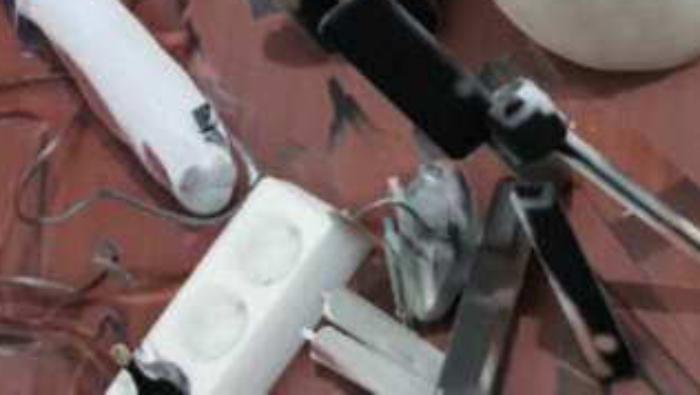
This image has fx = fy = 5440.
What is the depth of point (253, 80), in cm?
275.6
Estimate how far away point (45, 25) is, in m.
2.787
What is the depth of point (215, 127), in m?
2.722
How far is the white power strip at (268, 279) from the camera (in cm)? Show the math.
Actual span ≈ 11.2 cm
Opposite edges: (190, 387), (325, 202)
Apparent span = sqrt((325 - 190)^2 + (387 - 202)^2) = 229 px
Depth = focal length * actual span / apparent span = 5440 * 11.2 / 229 = 266.1 cm
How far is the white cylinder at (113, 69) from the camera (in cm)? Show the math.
Actual span ≈ 4.6 cm
Opposite edges: (84, 97), (150, 35)
Apparent span = sqrt((150 - 84)^2 + (97 - 35)^2) = 91 px
Depth = focal length * actual span / apparent span = 5440 * 4.6 / 91 = 275.0 cm
